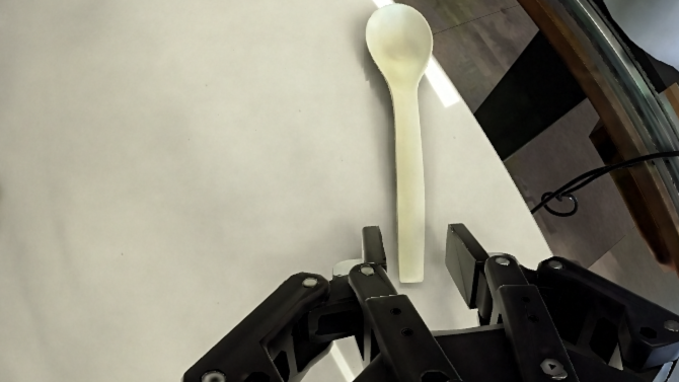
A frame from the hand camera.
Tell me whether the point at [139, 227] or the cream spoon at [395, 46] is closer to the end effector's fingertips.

the cream spoon

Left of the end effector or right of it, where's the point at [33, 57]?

left

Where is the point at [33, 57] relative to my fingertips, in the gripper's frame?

left 25.3 cm, up 10.5 cm, forward 6.7 cm

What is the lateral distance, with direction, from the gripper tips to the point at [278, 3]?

left 6.9 cm

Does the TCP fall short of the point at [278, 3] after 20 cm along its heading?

no

